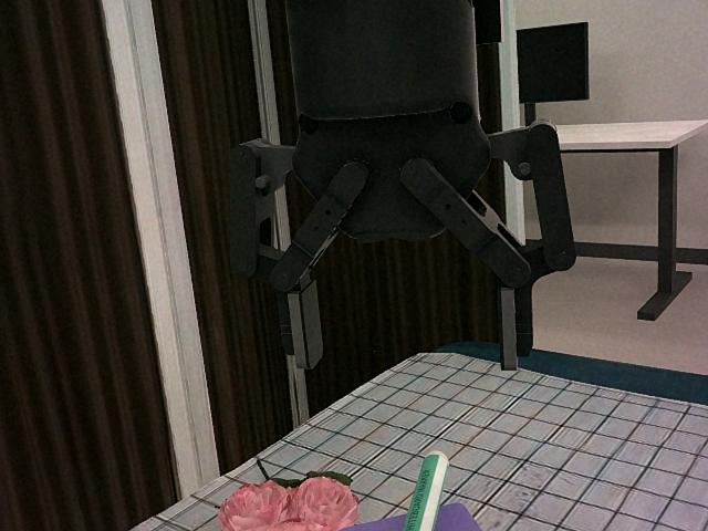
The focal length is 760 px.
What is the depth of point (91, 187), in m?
0.81
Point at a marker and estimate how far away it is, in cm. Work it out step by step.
Location: (426, 482)
Opposite edges: (414, 489), (441, 495)
Size in the image = sqrt((441 - 414)**2 + (495 - 489)**2) = 28 px
Real size ~ 1.4 cm
Distance = focal length * real size / size in the image = 760 * 1.4 / 28 = 38.0 cm
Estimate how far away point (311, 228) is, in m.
0.32
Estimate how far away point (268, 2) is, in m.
1.29
